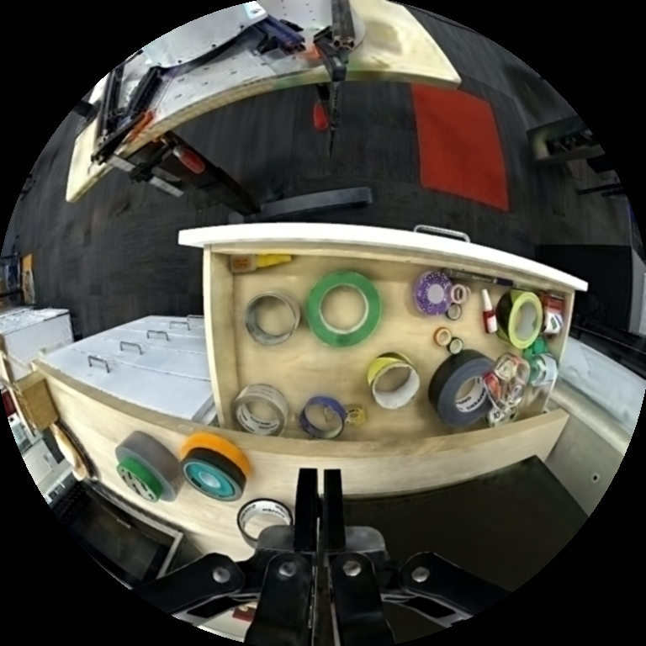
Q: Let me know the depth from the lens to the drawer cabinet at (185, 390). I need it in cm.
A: Approximately 38.5 centimeters.
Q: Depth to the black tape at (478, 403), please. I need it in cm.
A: Maybe 36.3 centimeters.
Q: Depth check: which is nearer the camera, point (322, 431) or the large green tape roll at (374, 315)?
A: The large green tape roll at (374, 315) is closest.
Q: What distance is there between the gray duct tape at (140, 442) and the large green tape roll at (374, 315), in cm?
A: Straight line: 44.2 centimeters.
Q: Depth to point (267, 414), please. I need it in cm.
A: About 42.5 centimeters.
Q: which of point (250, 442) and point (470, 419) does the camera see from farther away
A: point (470, 419)
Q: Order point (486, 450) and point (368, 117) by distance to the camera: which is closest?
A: I'd say point (486, 450).
